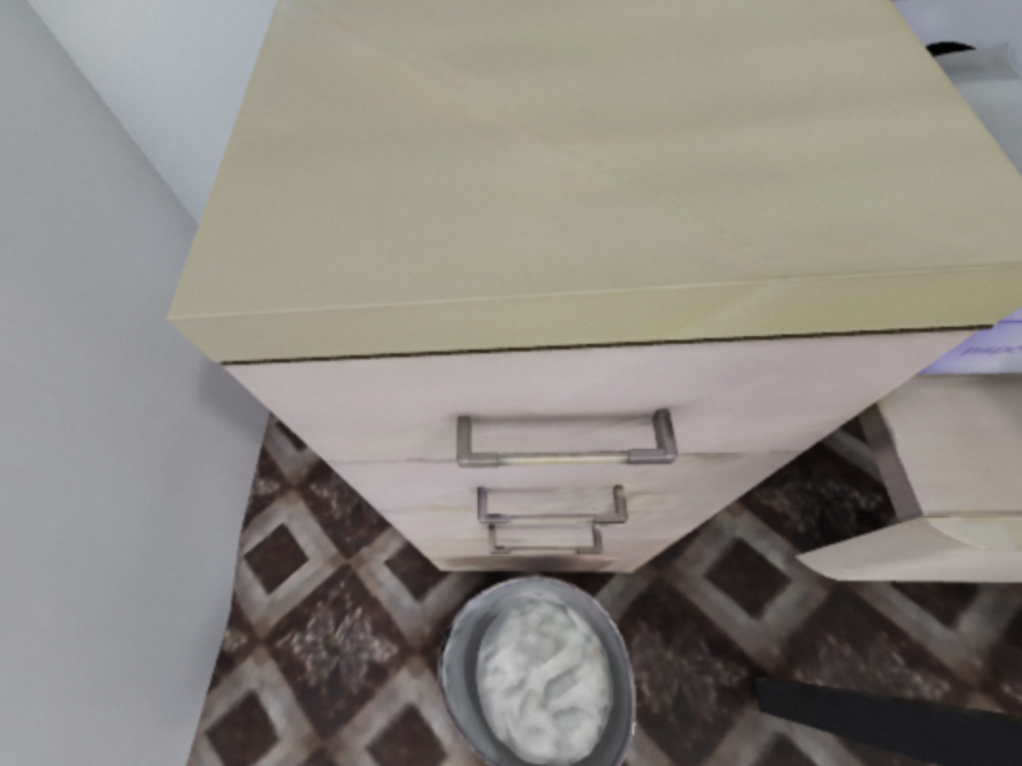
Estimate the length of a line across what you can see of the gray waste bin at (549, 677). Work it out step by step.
Actual size ≈ 22.2 cm
Edges: (458, 730), (625, 647)
Size in the image = sqrt((625 - 458)^2 + (730 - 647)^2) = 186 px
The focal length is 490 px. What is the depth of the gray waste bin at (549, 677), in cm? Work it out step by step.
Distance from the camera = focal length * actual size / size in the image = 490 * 22.2 / 186 = 58.5 cm
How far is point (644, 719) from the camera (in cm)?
74.1
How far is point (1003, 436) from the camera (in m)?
0.229
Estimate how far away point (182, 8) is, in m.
0.549
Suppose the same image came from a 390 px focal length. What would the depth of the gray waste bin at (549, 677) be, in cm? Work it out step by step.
Distance from the camera = focal length * actual size / size in the image = 390 * 22.2 / 186 = 46.5 cm
